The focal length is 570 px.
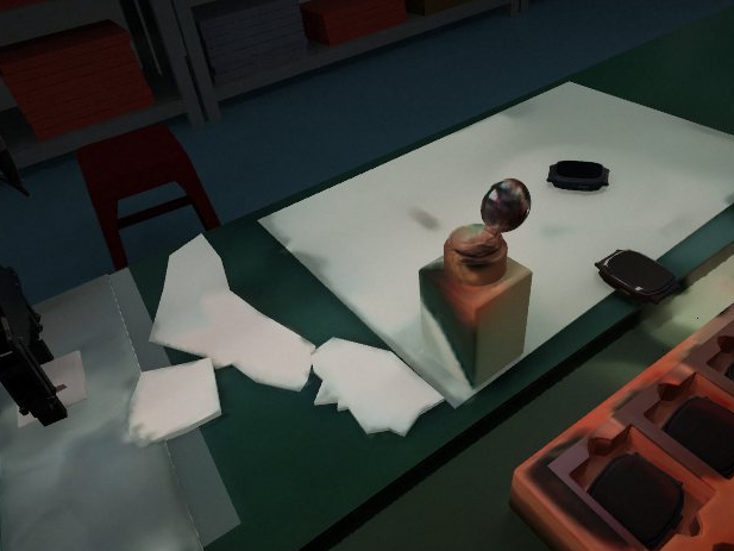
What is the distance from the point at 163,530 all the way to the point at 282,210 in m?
0.343

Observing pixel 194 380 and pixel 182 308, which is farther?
pixel 182 308

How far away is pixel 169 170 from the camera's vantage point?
4.701 feet

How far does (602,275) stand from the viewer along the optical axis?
1.477 feet

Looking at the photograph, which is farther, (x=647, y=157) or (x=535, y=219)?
(x=647, y=157)

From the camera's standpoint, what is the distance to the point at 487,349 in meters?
0.368

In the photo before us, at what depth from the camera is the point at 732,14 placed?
35.78 inches

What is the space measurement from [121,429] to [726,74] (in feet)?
2.673

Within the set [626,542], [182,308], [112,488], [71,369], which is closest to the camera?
[626,542]

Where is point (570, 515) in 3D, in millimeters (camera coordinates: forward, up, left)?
(295, -125, -106)

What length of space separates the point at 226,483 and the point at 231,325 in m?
0.144

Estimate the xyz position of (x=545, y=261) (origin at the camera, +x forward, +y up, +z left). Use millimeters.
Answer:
(484, 12, -153)

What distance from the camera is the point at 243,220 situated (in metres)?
0.589

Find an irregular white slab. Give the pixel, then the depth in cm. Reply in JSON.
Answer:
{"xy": [177, 408], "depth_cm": 39.7}

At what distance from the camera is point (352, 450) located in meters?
0.362

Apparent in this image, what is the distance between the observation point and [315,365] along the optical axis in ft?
1.368

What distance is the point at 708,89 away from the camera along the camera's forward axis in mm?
709

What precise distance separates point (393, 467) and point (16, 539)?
0.749ft
